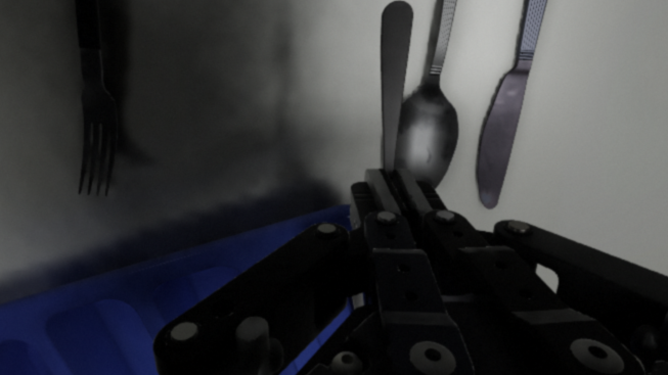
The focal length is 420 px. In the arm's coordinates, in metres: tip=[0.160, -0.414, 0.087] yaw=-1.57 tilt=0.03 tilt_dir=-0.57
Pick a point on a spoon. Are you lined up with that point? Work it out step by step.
Spoon: pixel (432, 110)
Going straight down, the gripper lands at: (354, 128)
Offset right in the image ≈ 0.045 m
Offset up in the image ≈ 0.010 m
Image right, in the arm's axes = (cos(yaw), sin(yaw)) = (cos(-1.57), sin(-1.57)) = (0.001, -1.000)
Image up, in the arm's axes = (-sin(yaw), cos(yaw)) = (1.000, 0.001)
Move = offset right * image right + offset up * image up = 0.045 * (0.001, -1.000) + 0.010 * (1.000, 0.001) = (0.010, -0.045) m
New position = tip + move = (0.160, -0.414) + (0.010, -0.045) = (0.170, -0.459) m
Distance to move = sqrt(0.010^2 + (-0.045)^2) = 0.046 m
Lined up (within 0.02 m)? 0.046 >= 0.02, so no
